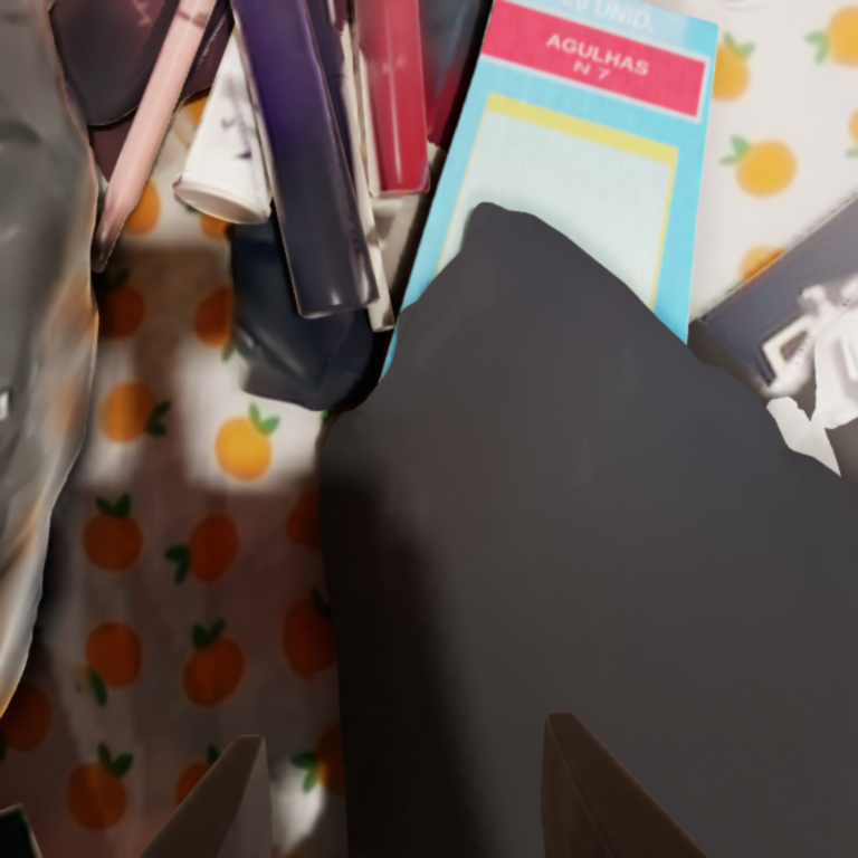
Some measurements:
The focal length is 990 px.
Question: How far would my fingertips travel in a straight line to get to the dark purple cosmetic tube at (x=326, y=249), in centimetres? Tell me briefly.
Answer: Distance is 17.5 cm.

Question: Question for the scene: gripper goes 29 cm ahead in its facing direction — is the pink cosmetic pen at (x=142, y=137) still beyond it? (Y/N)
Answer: N

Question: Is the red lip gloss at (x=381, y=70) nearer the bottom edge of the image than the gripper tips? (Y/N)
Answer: N.

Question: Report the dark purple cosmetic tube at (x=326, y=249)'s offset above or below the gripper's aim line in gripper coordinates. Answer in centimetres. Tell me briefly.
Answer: Move 1.0 cm up.

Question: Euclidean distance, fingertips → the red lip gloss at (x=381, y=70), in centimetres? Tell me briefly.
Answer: Looks like 20.5 cm.

